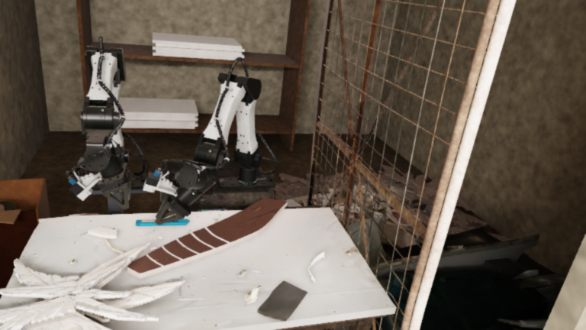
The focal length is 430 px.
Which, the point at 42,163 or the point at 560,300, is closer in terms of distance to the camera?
the point at 560,300

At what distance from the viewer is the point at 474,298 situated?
130.1cm

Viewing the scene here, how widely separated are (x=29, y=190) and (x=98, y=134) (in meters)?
0.631

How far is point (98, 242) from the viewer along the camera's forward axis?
1.122 metres

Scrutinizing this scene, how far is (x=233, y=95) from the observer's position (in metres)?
1.222

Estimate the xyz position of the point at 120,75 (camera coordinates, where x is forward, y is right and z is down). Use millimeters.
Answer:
(1267, -505, -262)

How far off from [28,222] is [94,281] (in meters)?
0.553

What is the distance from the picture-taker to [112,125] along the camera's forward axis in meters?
1.071

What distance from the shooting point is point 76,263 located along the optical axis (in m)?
1.036

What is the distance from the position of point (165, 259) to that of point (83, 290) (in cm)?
20.9

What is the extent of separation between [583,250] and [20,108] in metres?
2.755

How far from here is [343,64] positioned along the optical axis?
1314 millimetres

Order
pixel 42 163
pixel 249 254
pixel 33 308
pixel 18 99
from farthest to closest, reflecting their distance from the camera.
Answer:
pixel 42 163 → pixel 18 99 → pixel 249 254 → pixel 33 308

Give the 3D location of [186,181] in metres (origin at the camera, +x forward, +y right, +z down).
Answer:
(1.107, -0.272, 0.042)

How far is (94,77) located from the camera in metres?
1.121

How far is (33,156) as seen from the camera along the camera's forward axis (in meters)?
2.757
